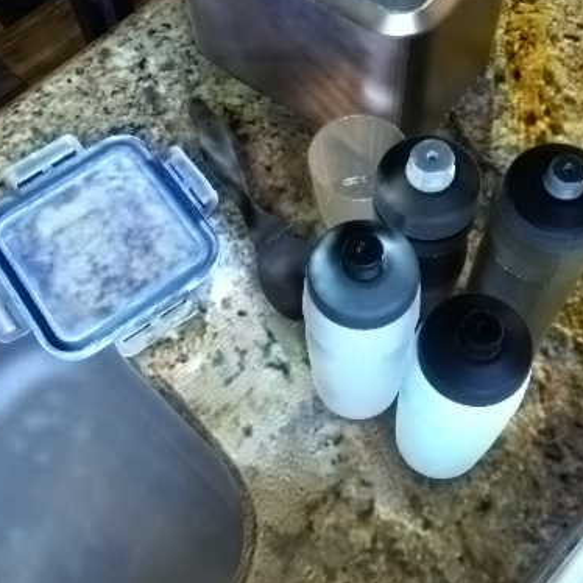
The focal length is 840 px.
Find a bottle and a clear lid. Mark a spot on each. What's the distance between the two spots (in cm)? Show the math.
Bottle: at (432, 420), depth ≈ 50.8 cm
Clear lid: at (111, 208), depth ≈ 75.7 cm
Difference in the image plane ≈ 29.3 cm
Depth difference = 75.7 - 50.8 = 24.9 cm
Total distance = √(difference in the image plane² + depth difference²) = √(29.3² + 24.9²) = 38.5 cm
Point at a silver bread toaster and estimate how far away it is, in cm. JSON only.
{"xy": [426, 35], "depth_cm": 61.4}
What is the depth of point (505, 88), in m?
0.817
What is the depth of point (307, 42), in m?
0.676
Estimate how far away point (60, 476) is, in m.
0.899
